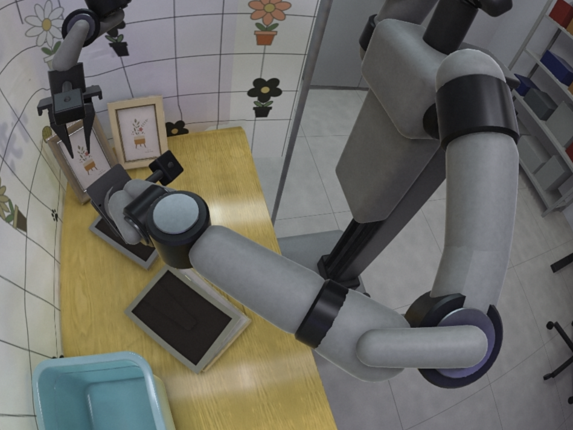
**what depth is the spot at 119,126 at
a. 51.3 inches
b. 27.7 inches
c. 14.9 inches
d. 8.1 inches**
b.

**Depth estimate for the spot at 482,404, please.
a. 14.7 inches
b. 32.5 inches
c. 48.3 inches
d. 21.9 inches**
c.

**What depth would a depth sensor at the camera report for the spot at 330,394?
a. 80.2 inches
b. 47.7 inches
c. 28.4 inches
d. 16.9 inches**
b.

**how far is the spot at 313,246 from the spot at 103,375 in real life
a. 60.1 inches
b. 40.6 inches**
b.

**Can you tell how far the spot at 290,263 is from the camera?
a. 10.9 inches
b. 7.7 inches**
a.

